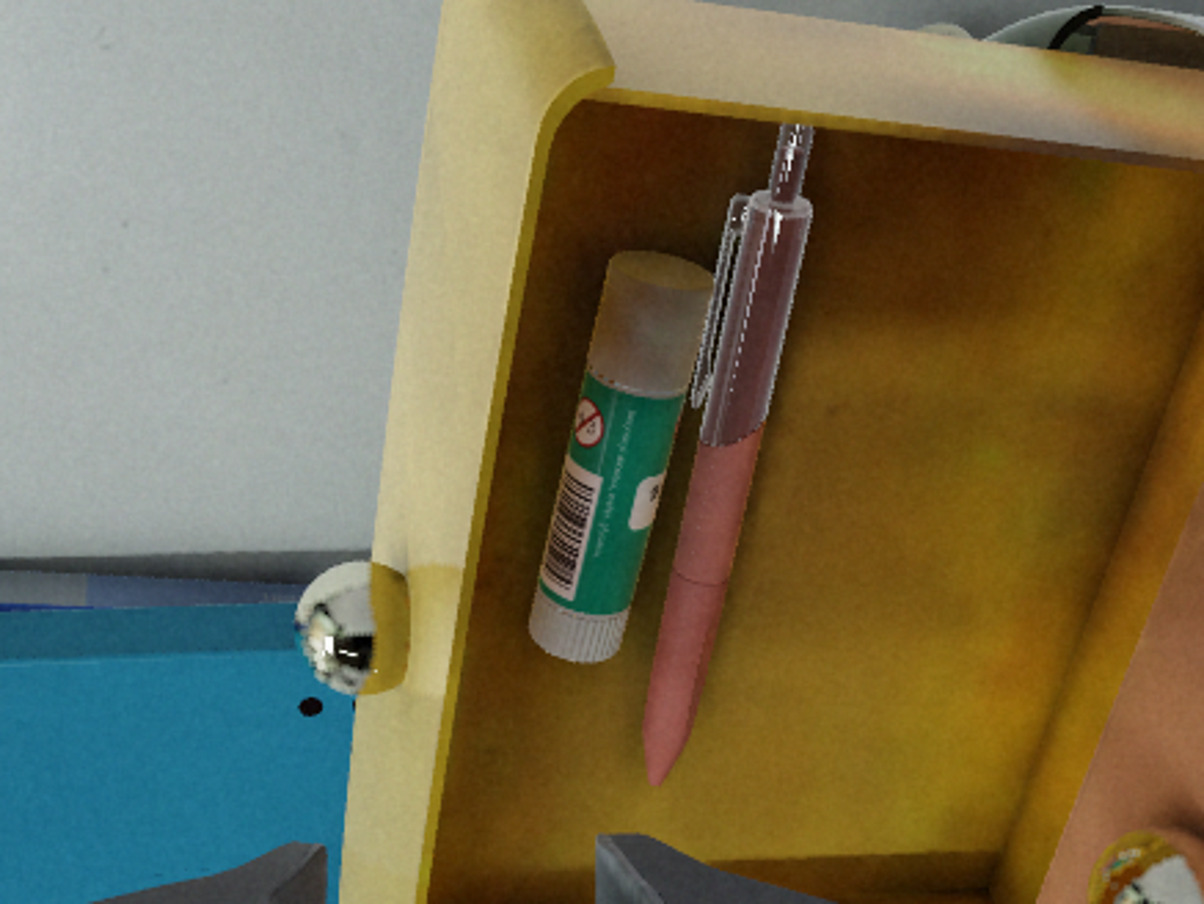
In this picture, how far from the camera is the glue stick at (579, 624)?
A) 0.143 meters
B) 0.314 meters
B)
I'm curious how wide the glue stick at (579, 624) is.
0.019 meters
